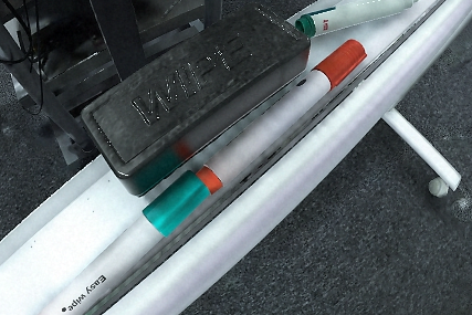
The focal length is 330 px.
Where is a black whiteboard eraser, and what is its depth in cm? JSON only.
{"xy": [179, 106], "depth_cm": 15.8}
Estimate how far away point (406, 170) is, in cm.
105.6
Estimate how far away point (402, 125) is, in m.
1.00
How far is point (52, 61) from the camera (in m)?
0.65
